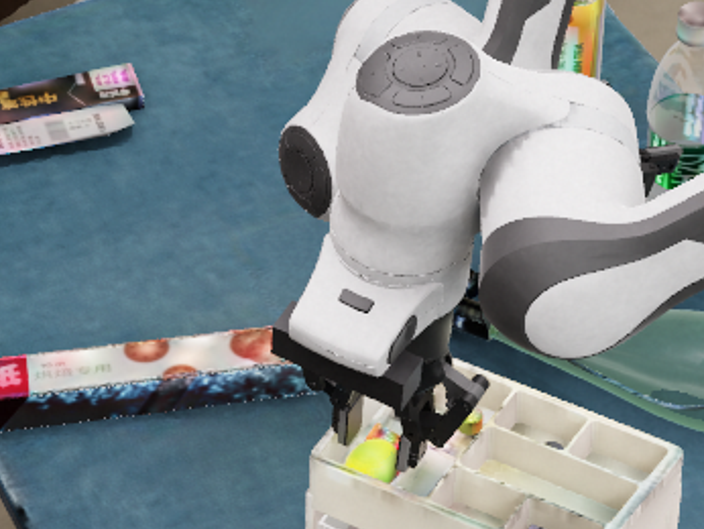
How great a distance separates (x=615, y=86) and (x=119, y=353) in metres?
0.549

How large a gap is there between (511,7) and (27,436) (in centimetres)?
55.1

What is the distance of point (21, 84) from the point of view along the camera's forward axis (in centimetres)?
249.9

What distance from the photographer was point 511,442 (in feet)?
6.126

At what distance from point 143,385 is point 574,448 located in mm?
451

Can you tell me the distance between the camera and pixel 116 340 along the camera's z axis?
89.37 inches

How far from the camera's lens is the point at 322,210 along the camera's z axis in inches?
79.98

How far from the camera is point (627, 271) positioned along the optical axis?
1.559 meters

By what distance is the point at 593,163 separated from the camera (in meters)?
1.599

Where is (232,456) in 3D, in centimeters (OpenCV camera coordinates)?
(-9.3, 15.0, 217.8)

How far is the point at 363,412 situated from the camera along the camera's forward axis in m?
1.897

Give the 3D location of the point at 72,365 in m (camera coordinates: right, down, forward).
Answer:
(-0.220, 0.079, 2.197)

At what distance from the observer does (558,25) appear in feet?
6.413

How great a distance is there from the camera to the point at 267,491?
7.062ft

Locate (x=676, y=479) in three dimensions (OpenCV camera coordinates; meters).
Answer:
(0.215, 0.142, 1.857)

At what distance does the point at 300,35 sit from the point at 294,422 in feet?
1.551

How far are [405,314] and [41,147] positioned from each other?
0.841 m
